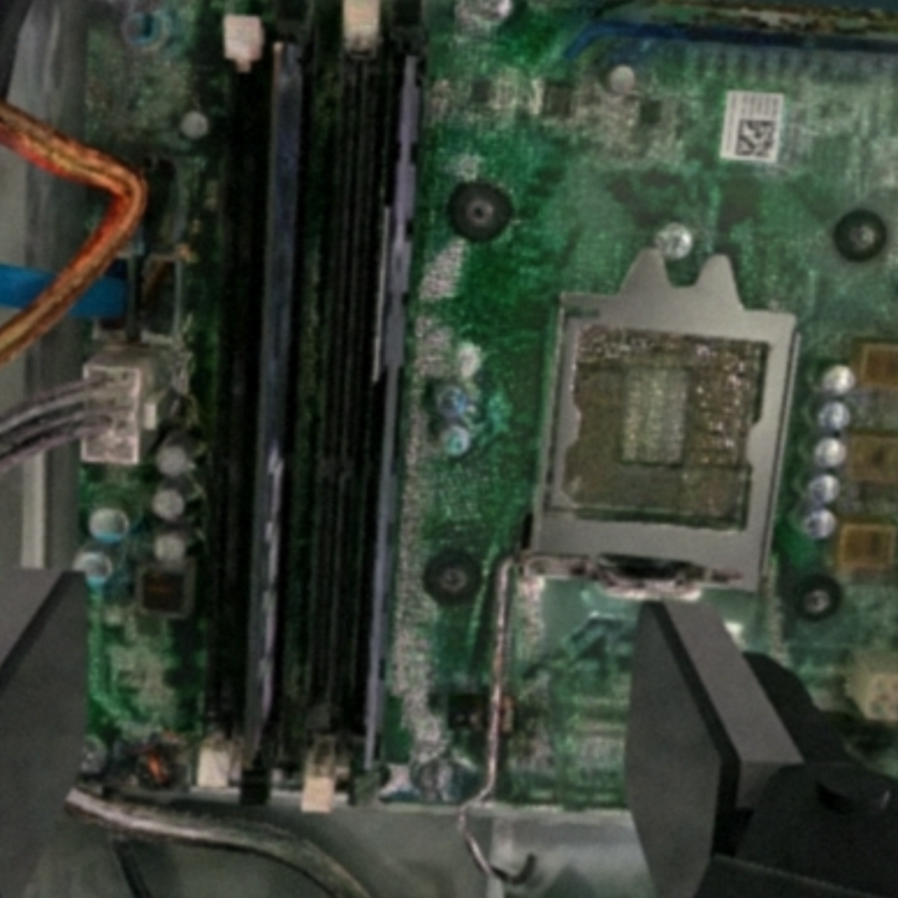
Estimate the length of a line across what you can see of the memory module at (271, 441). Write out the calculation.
Physical size ≈ 13.1 cm
Edge pixels: (258, 742), (289, 44)
Size in pixels = sqrt((289 - 258)^2 + (742 - 44)^2) = 699 px
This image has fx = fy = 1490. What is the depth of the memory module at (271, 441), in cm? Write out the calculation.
Distance from the camera = focal length * physical size / size in pixels = 1490 * 13.1 / 699 = 27.9 cm
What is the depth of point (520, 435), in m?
0.30
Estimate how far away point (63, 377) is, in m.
0.30
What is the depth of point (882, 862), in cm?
10.0
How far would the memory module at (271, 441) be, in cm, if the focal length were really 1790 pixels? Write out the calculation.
Distance from the camera = focal length * physical size / size in pixels = 1790 * 13.1 / 699 = 33.5 cm
